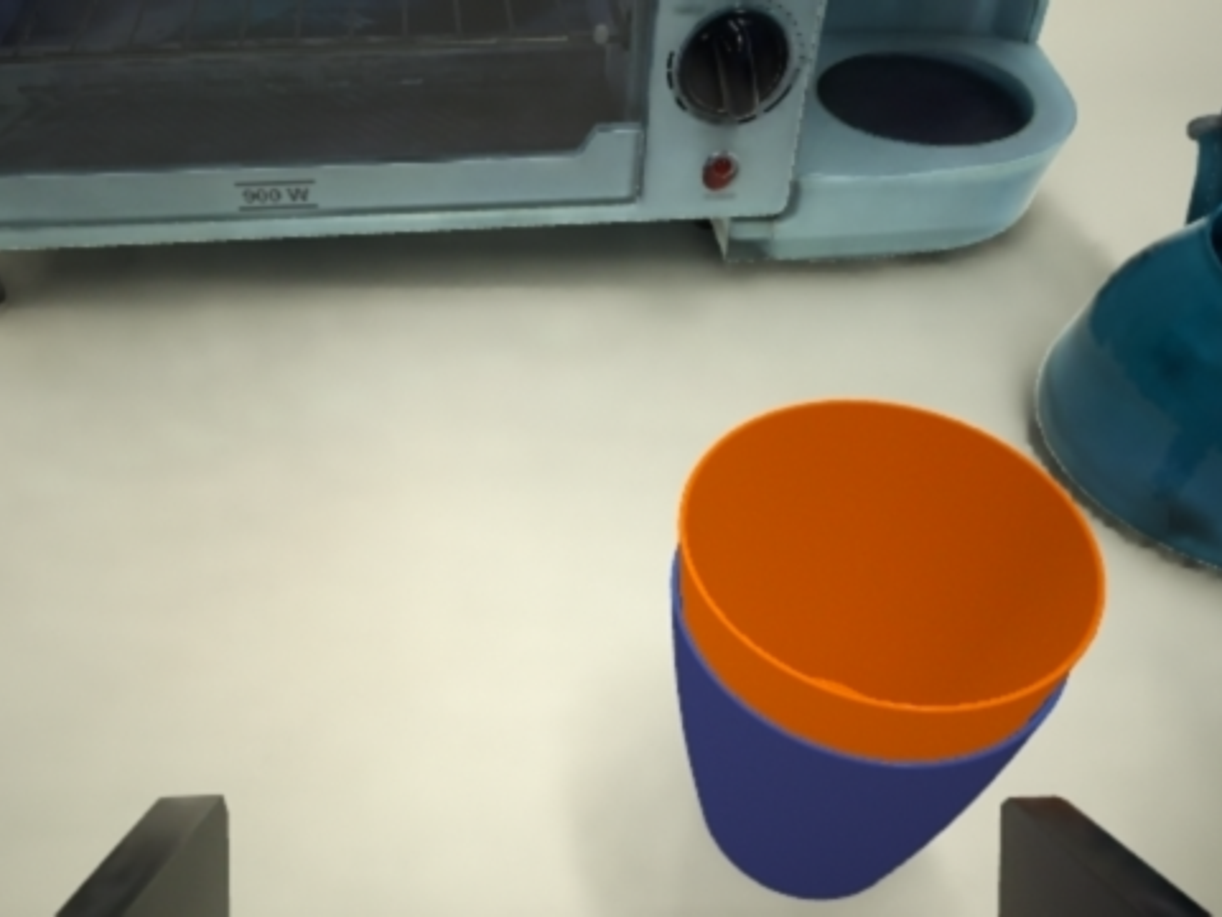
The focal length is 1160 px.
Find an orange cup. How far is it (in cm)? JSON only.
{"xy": [810, 536], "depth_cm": 26.7}
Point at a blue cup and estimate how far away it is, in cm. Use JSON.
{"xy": [866, 808], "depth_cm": 21.6}
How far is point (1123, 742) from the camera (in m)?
0.30
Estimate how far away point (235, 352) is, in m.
0.41
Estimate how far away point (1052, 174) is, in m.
0.51
